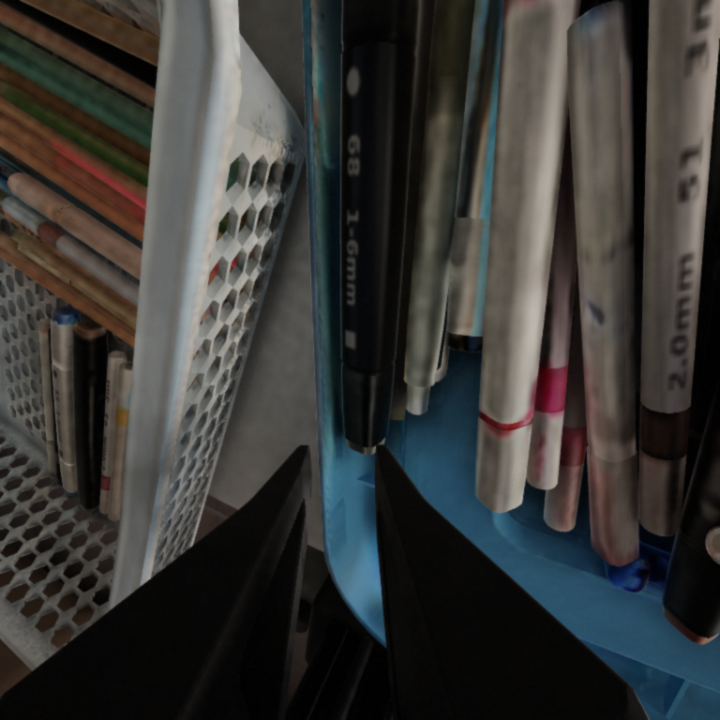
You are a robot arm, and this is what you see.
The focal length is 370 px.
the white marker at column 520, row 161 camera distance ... 8 centimeters
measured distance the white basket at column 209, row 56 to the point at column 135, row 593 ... 8 centimeters
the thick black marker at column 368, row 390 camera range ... 12 centimeters
